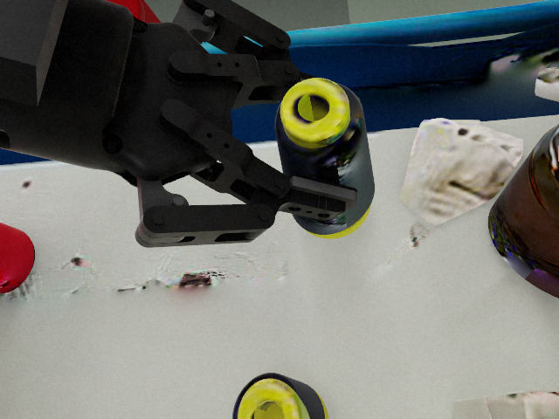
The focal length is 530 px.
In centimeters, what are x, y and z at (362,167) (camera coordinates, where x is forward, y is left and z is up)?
(27.5, -4.3, 2.2)

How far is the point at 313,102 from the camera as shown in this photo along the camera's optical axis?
0.841 feet

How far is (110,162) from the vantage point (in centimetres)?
23.2

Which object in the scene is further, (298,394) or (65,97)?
(298,394)

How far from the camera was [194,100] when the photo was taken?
249mm

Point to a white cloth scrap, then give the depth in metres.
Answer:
(448, 168), 0.391 metres

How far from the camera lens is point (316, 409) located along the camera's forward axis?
0.317 meters

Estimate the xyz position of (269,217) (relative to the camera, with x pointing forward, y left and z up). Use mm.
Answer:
(244, 5, -4)

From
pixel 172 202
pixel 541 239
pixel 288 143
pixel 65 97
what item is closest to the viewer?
pixel 65 97

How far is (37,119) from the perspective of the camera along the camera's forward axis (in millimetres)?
211

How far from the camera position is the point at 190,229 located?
0.228 metres

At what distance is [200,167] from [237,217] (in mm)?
33

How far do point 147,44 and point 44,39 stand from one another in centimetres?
9.3

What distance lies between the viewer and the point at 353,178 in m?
0.275

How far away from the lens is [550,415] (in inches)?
7.25

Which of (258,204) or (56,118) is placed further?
(258,204)

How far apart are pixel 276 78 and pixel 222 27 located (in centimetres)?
4.0

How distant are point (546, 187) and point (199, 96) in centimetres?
19.0
